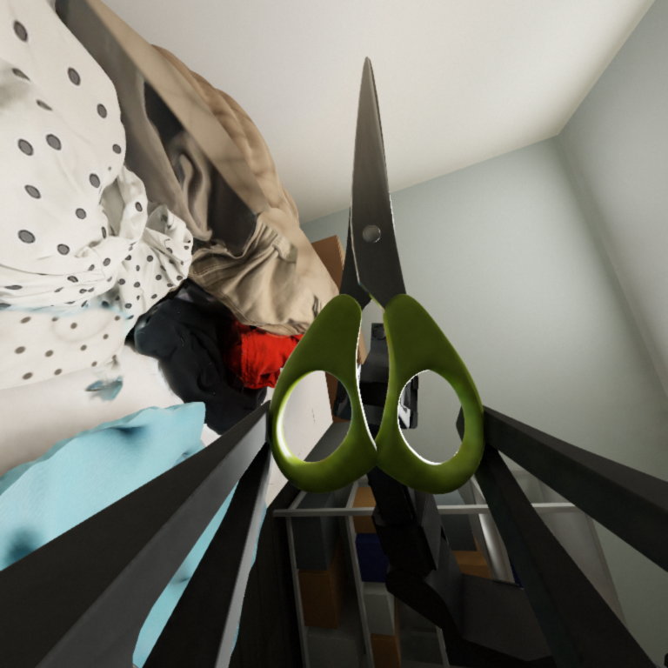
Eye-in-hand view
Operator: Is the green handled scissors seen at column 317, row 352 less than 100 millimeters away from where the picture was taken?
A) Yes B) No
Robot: A
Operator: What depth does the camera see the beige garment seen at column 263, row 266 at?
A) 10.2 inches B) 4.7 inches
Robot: A
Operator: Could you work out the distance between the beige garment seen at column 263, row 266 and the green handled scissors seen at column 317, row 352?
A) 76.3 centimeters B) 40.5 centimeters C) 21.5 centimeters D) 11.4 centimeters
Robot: C
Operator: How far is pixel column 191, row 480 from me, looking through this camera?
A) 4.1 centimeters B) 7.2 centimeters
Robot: A
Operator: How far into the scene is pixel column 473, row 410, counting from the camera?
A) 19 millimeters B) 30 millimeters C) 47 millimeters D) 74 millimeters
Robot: D
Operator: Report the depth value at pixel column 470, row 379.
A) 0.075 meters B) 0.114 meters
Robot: A
